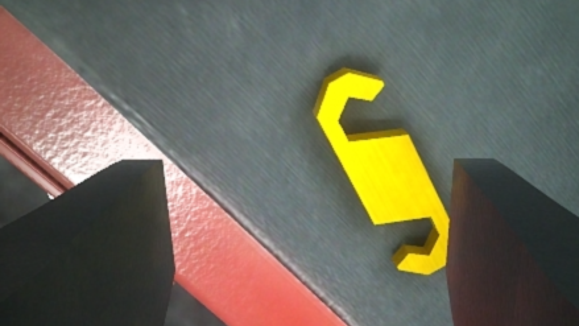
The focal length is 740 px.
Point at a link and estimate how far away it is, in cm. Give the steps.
Position in the image: (396, 186)
Opposite edges: (353, 187), (418, 155)
Span in pixels = sqrt((418 - 353)**2 + (187 - 155)**2) = 72 px
Actual span ~ 2.4 cm
Depth = focal length * actual span / span in pixels = 740 * 2.4 / 72 = 24.7 cm
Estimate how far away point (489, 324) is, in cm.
9.2
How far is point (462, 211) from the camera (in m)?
0.104
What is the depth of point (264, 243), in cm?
25.4
